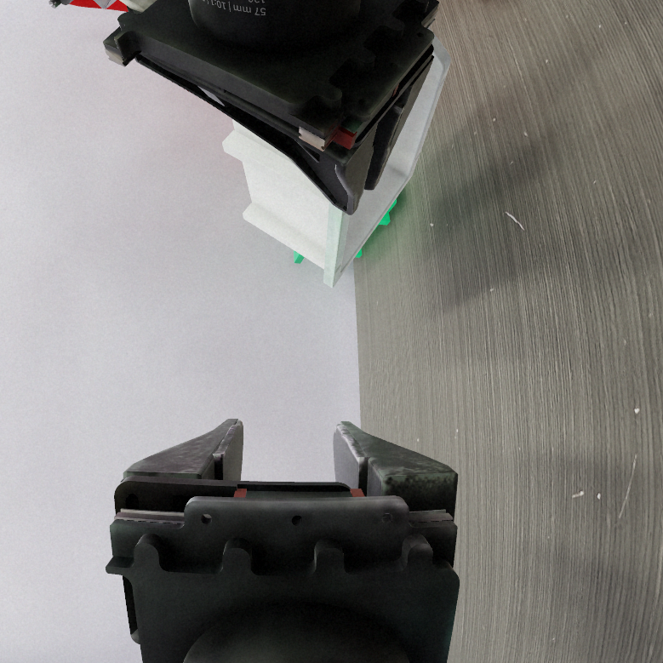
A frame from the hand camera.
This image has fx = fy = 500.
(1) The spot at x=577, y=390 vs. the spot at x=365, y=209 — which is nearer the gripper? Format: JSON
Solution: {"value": "spot at x=577, y=390"}
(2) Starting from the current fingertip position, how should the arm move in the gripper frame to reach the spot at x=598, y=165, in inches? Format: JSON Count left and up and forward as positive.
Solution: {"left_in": -7.0, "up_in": 5.7, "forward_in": 1.4}
